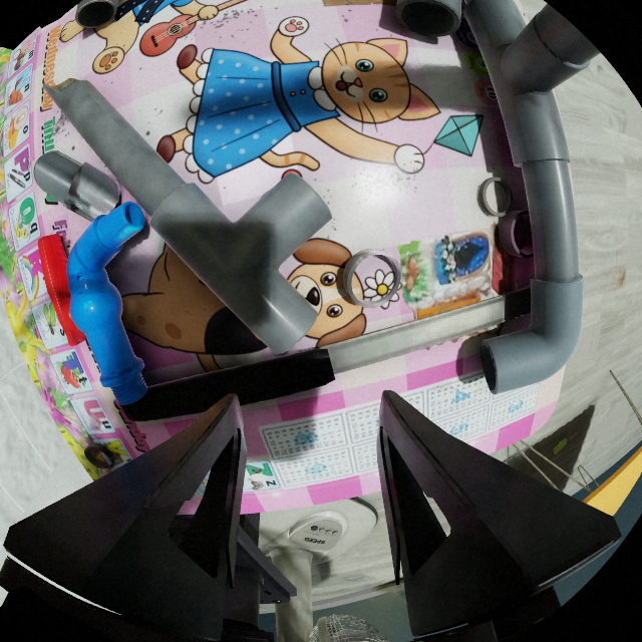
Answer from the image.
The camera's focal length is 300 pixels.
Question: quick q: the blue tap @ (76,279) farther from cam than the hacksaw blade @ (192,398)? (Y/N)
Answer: N

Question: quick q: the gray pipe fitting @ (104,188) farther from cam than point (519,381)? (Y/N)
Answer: N

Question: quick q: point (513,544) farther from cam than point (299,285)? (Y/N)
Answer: N

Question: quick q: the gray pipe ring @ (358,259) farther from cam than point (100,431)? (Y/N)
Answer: N

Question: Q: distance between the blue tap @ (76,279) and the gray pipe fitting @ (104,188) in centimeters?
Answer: 4.6 cm

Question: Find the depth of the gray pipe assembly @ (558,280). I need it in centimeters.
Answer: 11.7 cm

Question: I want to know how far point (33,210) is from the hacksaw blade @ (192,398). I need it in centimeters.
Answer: 15.2 cm

